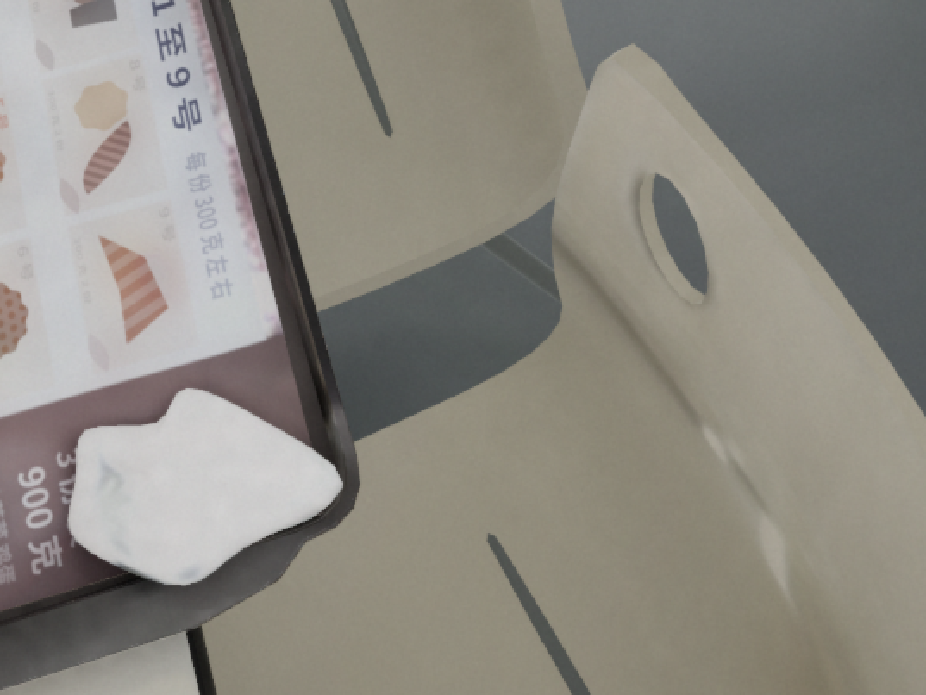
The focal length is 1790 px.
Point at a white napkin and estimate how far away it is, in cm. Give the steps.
Position in the image: (123, 494)
Opposite edges: (77, 542), (278, 429)
Size in pixels = √((278 − 77)² + (542 − 429)²) = 231 px
Physical size ≈ 10.5 cm
Depth = focal length × physical size ÷ size in pixels = 1790 × 10.5 ÷ 231 = 81.4 cm
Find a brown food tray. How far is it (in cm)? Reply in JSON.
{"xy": [107, 621], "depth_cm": 79.7}
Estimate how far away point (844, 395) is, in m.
0.753
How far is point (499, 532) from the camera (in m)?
1.154
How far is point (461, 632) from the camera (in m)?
1.131
